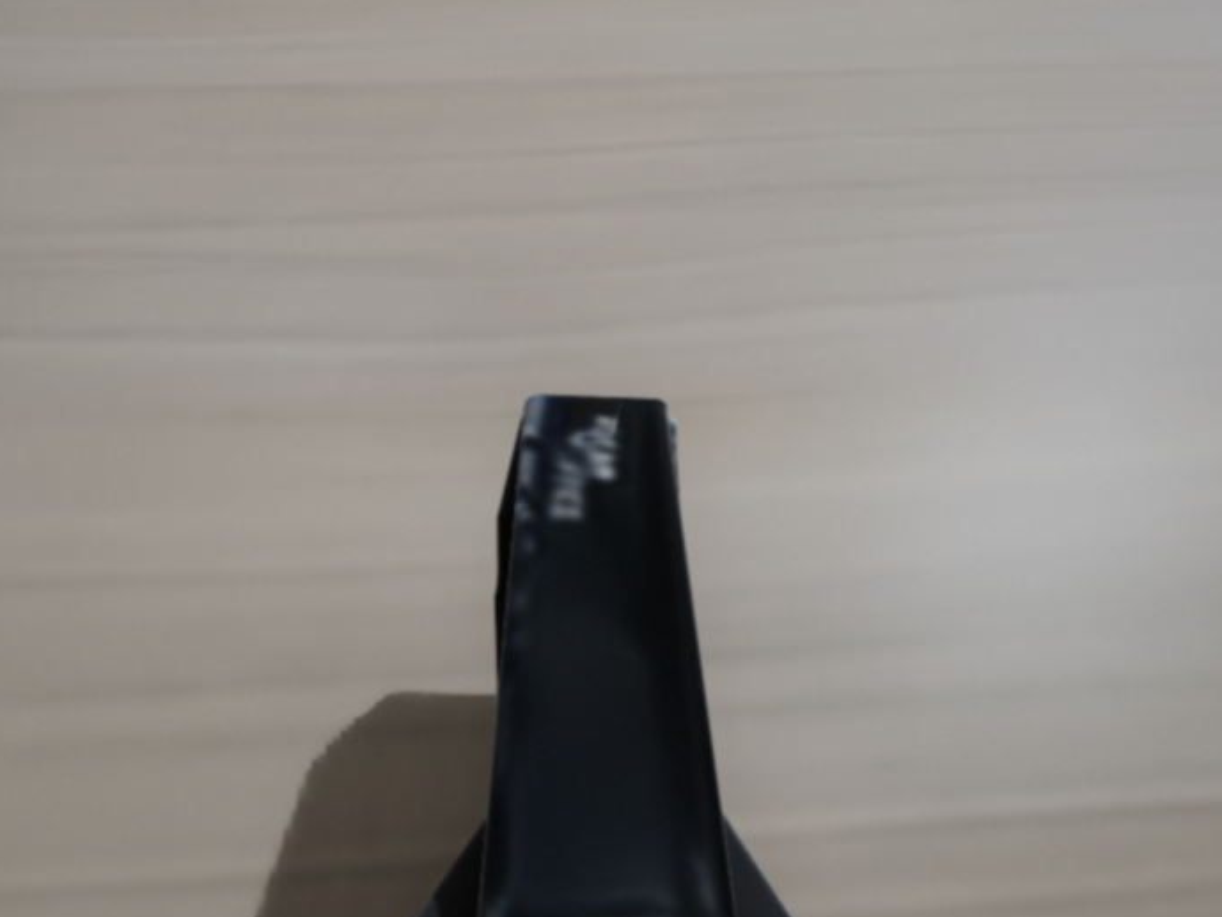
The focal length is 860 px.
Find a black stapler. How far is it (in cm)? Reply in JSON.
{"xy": [598, 495], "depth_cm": 13.0}
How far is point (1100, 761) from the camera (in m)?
0.20
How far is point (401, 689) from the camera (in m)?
0.20
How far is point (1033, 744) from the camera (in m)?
0.20
